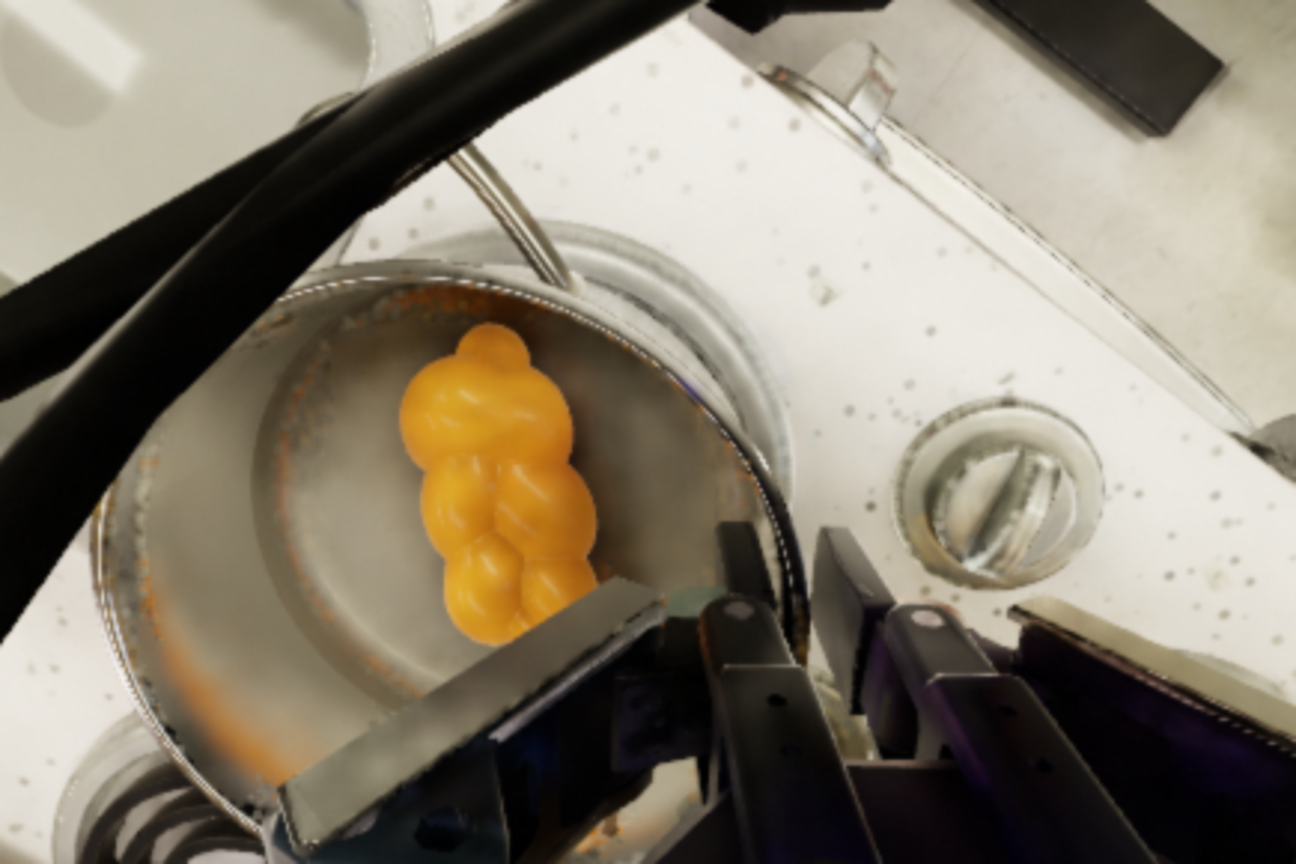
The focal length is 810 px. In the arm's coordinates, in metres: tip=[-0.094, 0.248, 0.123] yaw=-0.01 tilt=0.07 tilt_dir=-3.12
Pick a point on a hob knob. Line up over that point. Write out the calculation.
Hob knob: pixel (1008, 510)
Where the gripper would land: (768, 497)
Offset right in the image ≈ 0.058 m
Offset up in the image ≈ 0.003 m
Image right, in the arm's axes = (cos(yaw), sin(yaw)) = (cos(-0.01), sin(-0.01)) = (1.000, -0.010)
Image up, in the arm's axes = (-sin(yaw), cos(yaw)) = (0.010, 1.000)
Move = offset right × image right + offset up × image up = 0.058 × (1.000, -0.010) + 0.003 × (0.010, 1.000) = (0.058, 0.002) m
Target = tip + move = (-0.094, 0.248) + (0.058, 0.002) = (-0.036, 0.250) m
Length of the move = √(0.058² + 0.002²) = 0.058 m
Lined up to begin with (within 0.02 m)? 0.058 ≥ 0.02, so no
